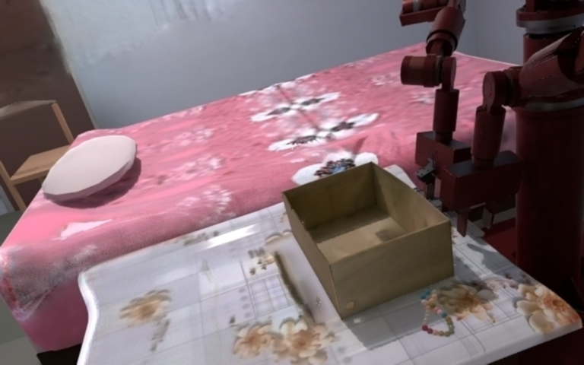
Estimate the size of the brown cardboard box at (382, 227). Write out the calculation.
Physical span ≈ 26.8 cm
Edge pixels: (306, 258), (435, 207)
Span in the image = √((435 − 306)² + (258 − 207)²) = 139 px
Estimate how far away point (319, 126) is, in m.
1.711
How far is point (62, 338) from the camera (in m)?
1.199
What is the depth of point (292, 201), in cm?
101.9
